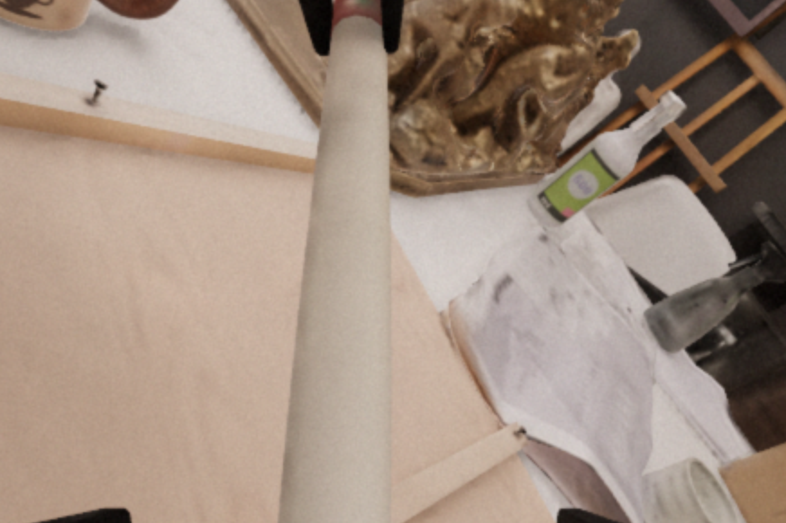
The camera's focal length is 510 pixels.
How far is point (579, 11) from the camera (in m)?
0.568
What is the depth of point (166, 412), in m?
0.246
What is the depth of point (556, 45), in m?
0.566
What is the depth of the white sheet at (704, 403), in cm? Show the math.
Real size ≈ 21.9 cm
Endpoints: (656, 345), (745, 452)
Size in the image = √((745 − 656)² + (452 − 345)²) = 139 px
Distance from the camera = focal length × real size / size in the image = 510 × 21.9 / 139 = 80.4 cm
